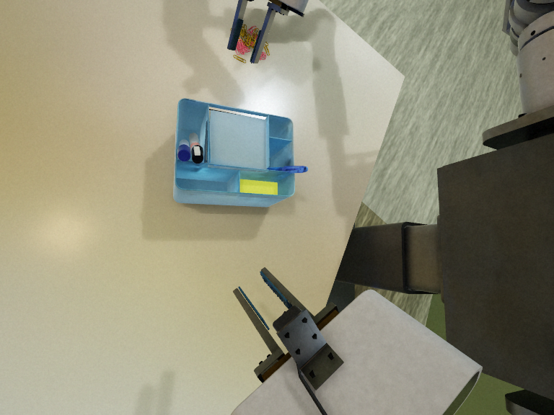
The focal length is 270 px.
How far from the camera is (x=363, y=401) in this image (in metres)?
0.171

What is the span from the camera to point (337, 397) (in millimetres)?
177

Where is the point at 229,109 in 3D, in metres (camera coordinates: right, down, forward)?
(-0.078, -0.162, 0.442)

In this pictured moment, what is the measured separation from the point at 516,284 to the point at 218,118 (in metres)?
0.474

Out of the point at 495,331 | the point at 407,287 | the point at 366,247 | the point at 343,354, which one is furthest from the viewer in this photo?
the point at 366,247

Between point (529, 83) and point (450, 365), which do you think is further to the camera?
point (529, 83)

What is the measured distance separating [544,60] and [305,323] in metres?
0.485

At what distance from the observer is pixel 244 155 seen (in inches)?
17.56

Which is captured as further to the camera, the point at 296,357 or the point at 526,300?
the point at 526,300

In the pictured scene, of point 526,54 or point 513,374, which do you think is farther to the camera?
point 526,54

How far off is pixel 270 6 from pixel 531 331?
0.586m

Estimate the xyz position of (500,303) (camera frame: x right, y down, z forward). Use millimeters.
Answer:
(292, 126, 350)

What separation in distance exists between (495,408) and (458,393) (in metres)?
1.203

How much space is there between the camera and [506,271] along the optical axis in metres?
0.348

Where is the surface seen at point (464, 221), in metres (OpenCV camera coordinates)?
(0.283, 0.021, 0.405)

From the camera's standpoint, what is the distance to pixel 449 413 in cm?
17.4

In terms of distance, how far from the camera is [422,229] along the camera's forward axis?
0.499 metres

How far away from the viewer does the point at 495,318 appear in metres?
0.353

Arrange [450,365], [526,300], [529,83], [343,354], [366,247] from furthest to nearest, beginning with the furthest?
1. [366,247]
2. [529,83]
3. [526,300]
4. [343,354]
5. [450,365]

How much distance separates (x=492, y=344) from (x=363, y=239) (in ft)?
1.000

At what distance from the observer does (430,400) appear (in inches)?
6.36

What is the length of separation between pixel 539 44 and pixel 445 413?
495 mm

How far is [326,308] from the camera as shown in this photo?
0.764 feet
